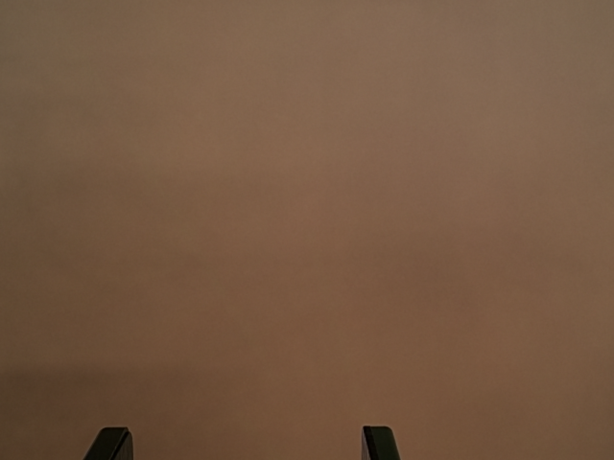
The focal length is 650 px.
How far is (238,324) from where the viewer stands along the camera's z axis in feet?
1.579

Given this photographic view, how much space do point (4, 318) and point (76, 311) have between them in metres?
0.050

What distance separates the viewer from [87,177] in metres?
0.465

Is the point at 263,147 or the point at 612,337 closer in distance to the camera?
the point at 263,147

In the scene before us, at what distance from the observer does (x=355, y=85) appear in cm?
47.7

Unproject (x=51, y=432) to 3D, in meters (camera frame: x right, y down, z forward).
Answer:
(-0.186, 0.148, 0.475)

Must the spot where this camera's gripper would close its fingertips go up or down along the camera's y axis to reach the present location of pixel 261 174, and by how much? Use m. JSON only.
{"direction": "up", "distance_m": 0.097}

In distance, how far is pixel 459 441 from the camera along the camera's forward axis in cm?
50.2

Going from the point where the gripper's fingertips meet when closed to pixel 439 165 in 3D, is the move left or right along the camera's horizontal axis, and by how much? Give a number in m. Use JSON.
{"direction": "right", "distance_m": 0.114}

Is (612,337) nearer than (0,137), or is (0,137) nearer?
(0,137)

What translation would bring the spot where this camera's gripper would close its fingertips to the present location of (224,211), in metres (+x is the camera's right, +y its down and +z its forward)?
(-0.046, -0.070, 0.316)

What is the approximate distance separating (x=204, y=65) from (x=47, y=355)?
238 millimetres

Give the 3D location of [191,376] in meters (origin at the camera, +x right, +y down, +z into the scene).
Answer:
(-0.085, 0.108, 0.481)

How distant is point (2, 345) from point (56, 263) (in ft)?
0.232

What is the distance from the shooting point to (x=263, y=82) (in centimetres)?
47.2

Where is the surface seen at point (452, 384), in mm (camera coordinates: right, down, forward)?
(111, 119, 499)

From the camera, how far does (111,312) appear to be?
0.473 m

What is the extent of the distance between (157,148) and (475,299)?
0.861ft

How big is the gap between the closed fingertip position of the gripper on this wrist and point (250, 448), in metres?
0.347

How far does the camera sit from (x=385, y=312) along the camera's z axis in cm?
49.0

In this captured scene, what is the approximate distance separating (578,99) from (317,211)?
21.6 centimetres

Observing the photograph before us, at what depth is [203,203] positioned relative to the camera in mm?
473

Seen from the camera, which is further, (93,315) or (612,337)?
(612,337)

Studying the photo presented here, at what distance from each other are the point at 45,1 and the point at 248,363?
296 millimetres

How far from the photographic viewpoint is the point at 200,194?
47.3cm
